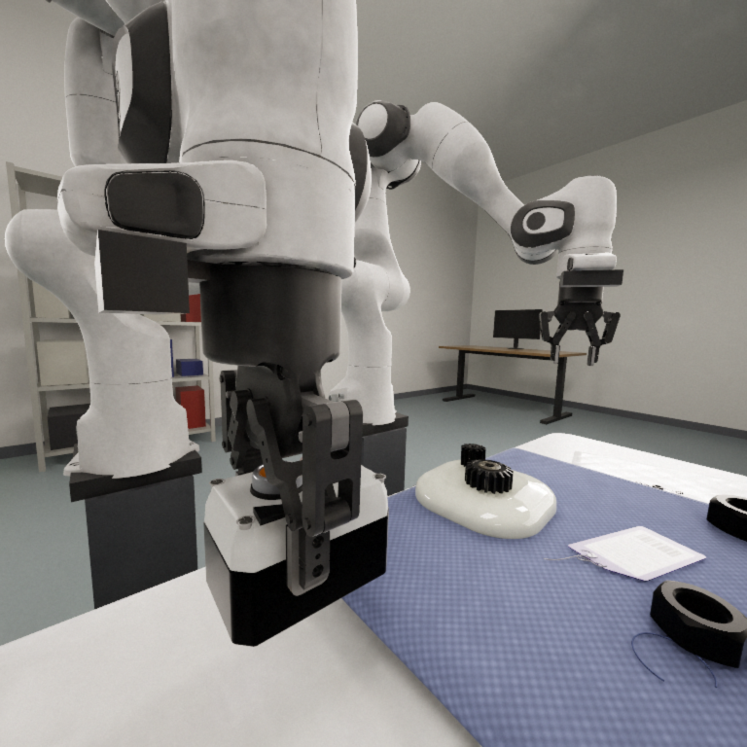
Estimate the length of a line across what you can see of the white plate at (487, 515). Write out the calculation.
True size: about 15.1 cm
Opposite edges: (415, 487), (555, 513)
Size in pixels = sqrt((555 - 415)^2 + (513 - 487)^2) = 142 px
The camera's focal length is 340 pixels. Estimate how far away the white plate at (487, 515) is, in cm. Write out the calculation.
Depth = focal length * true size / size in pixels = 340 * 15.1 / 142 = 36.2 cm
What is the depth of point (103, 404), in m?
0.513
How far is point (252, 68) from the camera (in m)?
0.141
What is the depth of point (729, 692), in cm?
19.6
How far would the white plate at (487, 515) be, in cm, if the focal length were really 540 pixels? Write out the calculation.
Depth = focal length * true size / size in pixels = 540 * 15.1 / 142 = 57.4 cm
